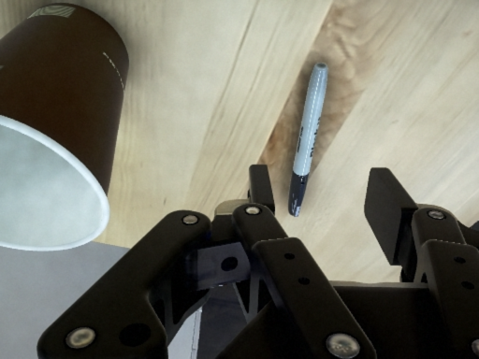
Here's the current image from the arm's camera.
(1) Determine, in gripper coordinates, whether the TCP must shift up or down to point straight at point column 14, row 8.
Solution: up
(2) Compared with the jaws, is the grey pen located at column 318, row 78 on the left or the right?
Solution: right
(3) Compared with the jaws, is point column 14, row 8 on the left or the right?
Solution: left
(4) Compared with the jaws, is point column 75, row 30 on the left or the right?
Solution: left
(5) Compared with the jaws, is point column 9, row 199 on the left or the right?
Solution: left
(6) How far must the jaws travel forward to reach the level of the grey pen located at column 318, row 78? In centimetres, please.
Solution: 8.8
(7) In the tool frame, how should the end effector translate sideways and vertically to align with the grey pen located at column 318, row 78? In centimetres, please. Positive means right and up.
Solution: (1.4, 2.6)
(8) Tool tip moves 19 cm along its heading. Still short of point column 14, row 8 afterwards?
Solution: No
